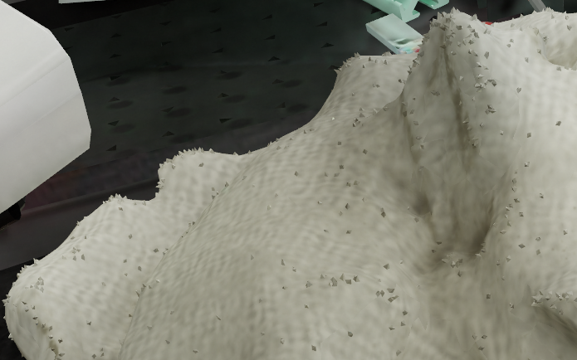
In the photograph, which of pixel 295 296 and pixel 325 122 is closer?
pixel 295 296

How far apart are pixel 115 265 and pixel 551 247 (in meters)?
0.164

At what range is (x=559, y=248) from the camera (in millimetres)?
514

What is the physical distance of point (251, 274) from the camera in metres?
0.519

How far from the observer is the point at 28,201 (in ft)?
2.628

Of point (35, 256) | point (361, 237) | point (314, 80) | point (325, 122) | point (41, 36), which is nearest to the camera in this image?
point (41, 36)

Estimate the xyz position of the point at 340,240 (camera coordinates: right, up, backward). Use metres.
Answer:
(0.015, -0.017, -0.525)

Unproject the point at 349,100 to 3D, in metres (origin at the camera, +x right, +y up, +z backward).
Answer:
(0.019, 0.025, -0.582)

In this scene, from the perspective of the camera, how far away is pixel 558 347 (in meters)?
0.513

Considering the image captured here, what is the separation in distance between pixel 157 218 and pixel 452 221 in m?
0.129

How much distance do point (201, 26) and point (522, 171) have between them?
40.1cm

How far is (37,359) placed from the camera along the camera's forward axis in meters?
0.591

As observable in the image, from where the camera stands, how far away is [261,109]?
803mm

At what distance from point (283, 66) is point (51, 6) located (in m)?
0.114

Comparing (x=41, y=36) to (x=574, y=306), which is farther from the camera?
(x=574, y=306)

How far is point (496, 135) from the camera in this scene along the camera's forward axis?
20.57 inches

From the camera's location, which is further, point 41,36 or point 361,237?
point 361,237

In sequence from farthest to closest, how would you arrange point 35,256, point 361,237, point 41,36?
point 35,256 → point 361,237 → point 41,36

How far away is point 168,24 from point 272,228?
39.7 cm

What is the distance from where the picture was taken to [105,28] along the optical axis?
0.928 m

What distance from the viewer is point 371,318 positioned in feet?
1.669

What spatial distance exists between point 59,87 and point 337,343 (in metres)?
0.250

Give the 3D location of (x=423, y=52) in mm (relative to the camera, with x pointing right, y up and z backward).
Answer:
(39, 37, -541)
